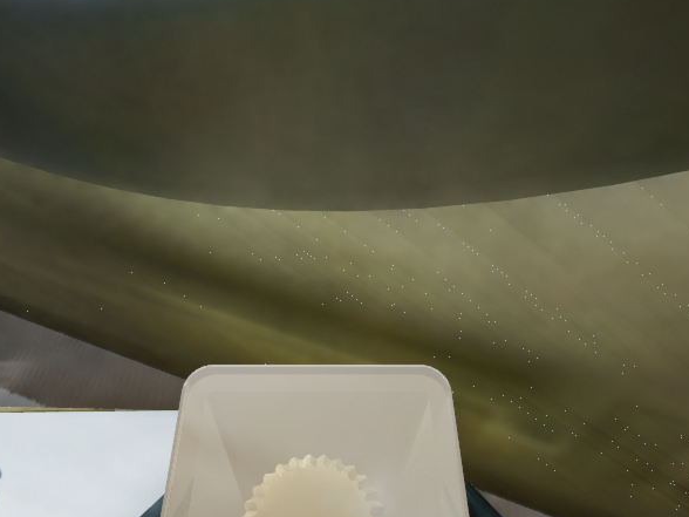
Relative to the surface at (148,516), how far back does the surface at (109,516) sit? Measure in cm. A rough figure will do. -> 2 cm
Camera distance of the surface at (115,503)? Measure in cm. A rough figure will do. -> 10 cm
Checking: how far is the surface at (29,454) from my camera right now? Measure in cm. A rough figure will do. -> 11 cm
